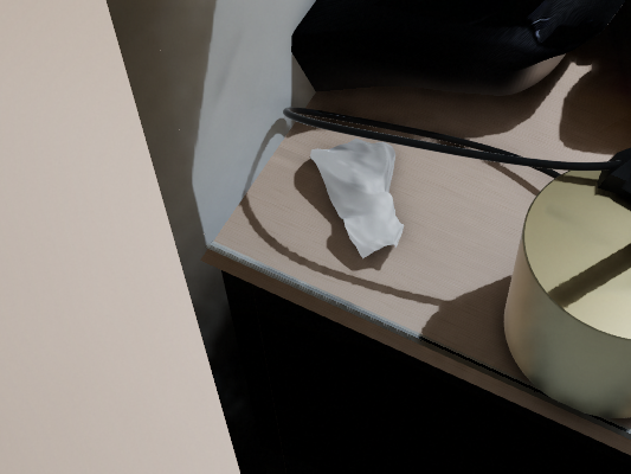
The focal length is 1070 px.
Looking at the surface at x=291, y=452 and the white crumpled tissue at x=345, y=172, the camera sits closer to the white crumpled tissue at x=345, y=172.
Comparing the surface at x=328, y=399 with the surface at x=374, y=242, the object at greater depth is the surface at x=328, y=399.
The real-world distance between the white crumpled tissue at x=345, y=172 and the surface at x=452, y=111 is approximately 10.4 cm.
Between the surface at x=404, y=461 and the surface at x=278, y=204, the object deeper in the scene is the surface at x=404, y=461.
